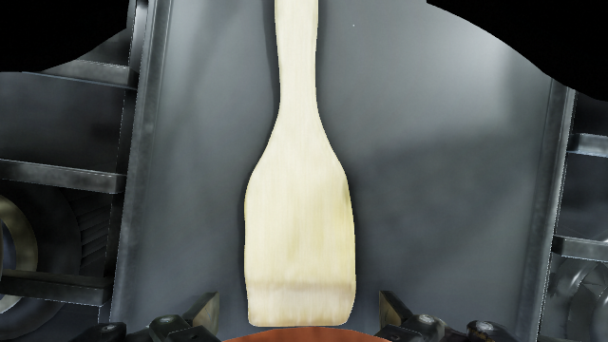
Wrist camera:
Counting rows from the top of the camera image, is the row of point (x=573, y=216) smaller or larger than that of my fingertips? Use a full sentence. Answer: The row number is smaller for point (x=573, y=216).
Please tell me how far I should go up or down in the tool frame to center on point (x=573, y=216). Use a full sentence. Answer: For the arm to point straight at point (x=573, y=216), its up/down shift in the end effector's frame is 1.7 in up.
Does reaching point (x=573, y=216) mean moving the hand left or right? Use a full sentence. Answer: Point (x=573, y=216) lies to the gripper's right.
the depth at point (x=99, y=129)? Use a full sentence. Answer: Along the camera's viewing axis, point (x=99, y=129) is 8.8 in out.
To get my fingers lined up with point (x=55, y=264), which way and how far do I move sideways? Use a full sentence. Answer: To be in line with point (x=55, y=264), the fingertips should slide 6.7 in left.
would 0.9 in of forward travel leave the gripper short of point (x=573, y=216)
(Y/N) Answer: Y.
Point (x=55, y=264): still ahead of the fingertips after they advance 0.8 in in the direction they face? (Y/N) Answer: Y.
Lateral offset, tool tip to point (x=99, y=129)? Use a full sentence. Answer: The horizontal offset in the image from the tool tip to point (x=99, y=129) is 5.7 in left.
